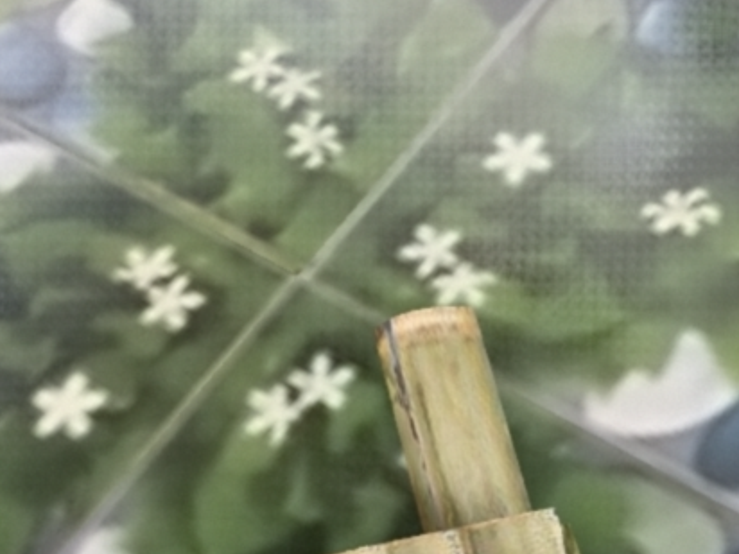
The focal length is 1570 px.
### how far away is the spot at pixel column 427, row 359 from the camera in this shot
0.475m

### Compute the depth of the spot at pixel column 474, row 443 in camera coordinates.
0.458m

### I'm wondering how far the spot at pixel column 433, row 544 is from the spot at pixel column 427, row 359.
0.074m

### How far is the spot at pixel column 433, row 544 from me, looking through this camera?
0.416m

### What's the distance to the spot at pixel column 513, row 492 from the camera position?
0.452m

